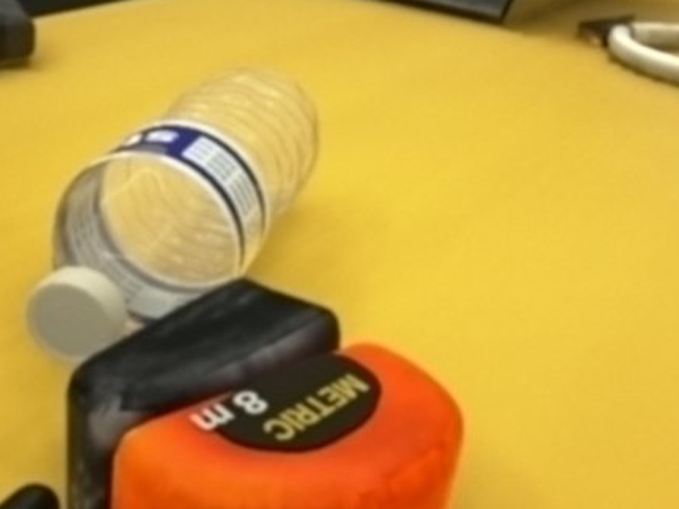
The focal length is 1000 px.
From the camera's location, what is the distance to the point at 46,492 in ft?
0.62

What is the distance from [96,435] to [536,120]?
429 mm

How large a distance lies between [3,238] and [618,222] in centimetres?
27.4

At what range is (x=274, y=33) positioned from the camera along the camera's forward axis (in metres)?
0.74

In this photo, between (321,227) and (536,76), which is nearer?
(321,227)

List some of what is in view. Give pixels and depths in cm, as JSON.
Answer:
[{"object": "orange tape measure", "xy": [225, 450], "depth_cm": 22.0}, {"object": "clear plastic water bottle", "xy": [168, 239], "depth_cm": 29.6}]

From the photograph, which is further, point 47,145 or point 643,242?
point 47,145

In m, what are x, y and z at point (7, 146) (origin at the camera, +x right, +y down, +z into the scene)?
(-0.160, -0.052, 0.482)

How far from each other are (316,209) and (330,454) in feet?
0.77

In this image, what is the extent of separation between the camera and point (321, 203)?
455 millimetres

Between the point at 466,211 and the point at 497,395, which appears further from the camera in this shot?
the point at 466,211

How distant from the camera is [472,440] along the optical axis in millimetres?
301

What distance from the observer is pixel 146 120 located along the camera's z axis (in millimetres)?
536

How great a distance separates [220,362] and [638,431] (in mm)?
144

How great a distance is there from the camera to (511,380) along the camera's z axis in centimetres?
33.4

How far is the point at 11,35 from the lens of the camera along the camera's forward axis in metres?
0.59

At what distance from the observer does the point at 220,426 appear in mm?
225

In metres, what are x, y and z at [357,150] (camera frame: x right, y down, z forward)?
(0.010, -0.055, 0.525)
